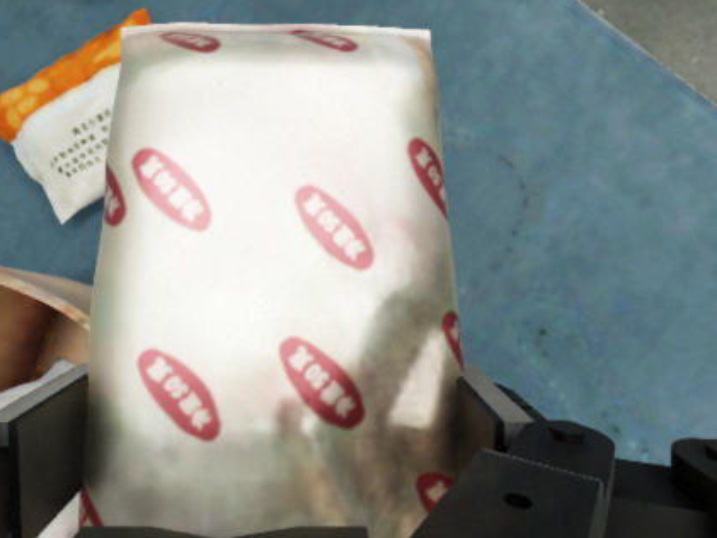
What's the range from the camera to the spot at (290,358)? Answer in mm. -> Approx. 92 mm.
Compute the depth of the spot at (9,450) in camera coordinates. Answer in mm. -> Approx. 74 mm.
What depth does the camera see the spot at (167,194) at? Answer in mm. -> Approx. 93 mm.
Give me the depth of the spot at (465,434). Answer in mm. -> Approx. 95 mm.
